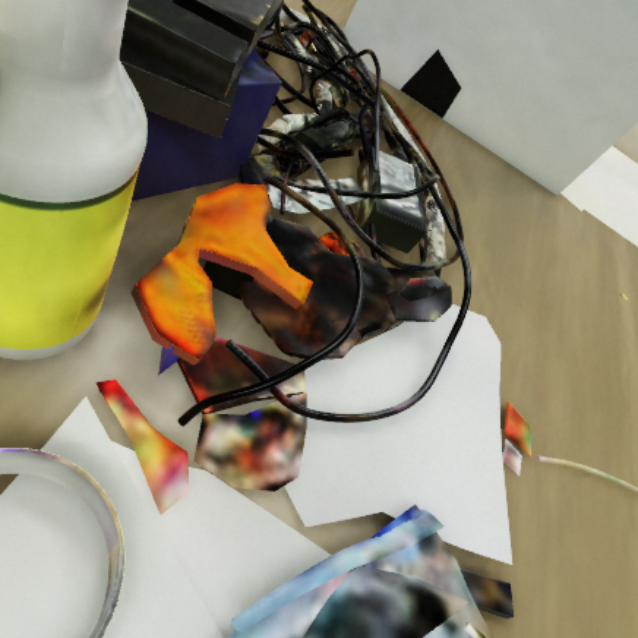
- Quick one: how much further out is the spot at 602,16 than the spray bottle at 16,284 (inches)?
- 10.9 inches
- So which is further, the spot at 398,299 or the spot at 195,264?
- The spot at 398,299
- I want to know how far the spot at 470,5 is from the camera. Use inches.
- 19.2 inches
